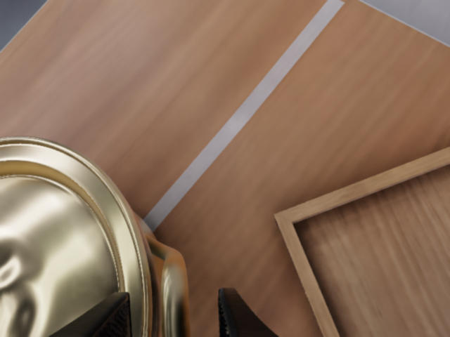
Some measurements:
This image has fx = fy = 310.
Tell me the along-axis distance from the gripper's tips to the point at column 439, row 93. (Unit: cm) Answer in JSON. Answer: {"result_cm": 8.9}
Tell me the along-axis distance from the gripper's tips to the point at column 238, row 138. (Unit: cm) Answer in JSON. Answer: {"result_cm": 11.2}
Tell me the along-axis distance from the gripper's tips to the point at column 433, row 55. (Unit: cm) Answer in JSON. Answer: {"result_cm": 9.9}
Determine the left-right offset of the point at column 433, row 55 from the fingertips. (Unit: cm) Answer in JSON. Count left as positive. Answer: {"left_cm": -15.8}
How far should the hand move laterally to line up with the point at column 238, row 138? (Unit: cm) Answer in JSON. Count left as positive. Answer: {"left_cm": -3.2}
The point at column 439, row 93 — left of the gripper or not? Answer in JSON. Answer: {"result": false}
